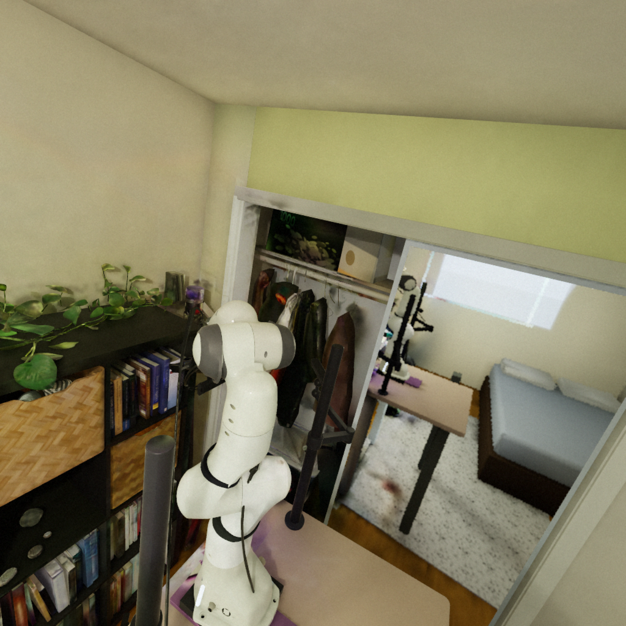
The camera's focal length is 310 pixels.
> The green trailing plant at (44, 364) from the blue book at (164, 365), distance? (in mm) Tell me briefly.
roughly 420 mm
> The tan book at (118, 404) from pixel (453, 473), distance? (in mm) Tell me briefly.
roughly 1361 mm
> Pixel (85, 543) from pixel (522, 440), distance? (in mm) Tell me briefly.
roughly 1716 mm
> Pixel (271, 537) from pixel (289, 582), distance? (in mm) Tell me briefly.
roughly 138 mm
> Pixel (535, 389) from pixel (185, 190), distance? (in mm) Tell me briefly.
roughly 1719 mm
